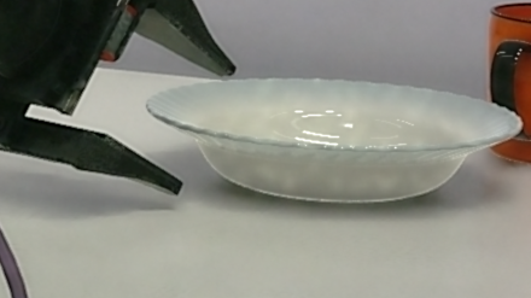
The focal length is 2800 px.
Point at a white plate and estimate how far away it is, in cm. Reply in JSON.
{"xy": [337, 163], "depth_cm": 151.3}
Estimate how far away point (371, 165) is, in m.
1.52
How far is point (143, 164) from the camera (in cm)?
149.7
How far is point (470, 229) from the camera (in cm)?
148.8
